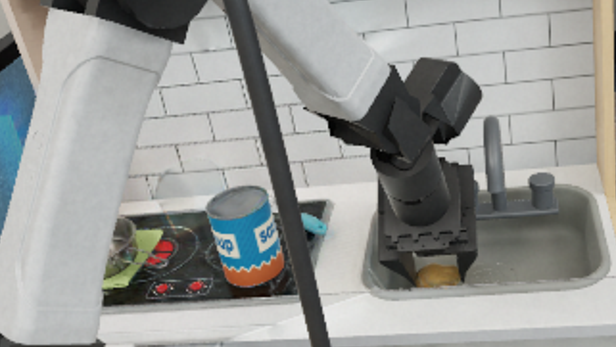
Am I right that the spot at (x=352, y=340) is closer to the camera than the spot at (x=158, y=282), or not? Yes.
Report the depth value at the soup can at (x=227, y=209). Report lengths in cm. 84.6 centimeters.
what depth is the spot at (x=271, y=227) at
Report lengths in cm. 85.3 centimeters.
What's the range from the camera to the spot at (x=369, y=25) in cm? 91.9 centimeters.
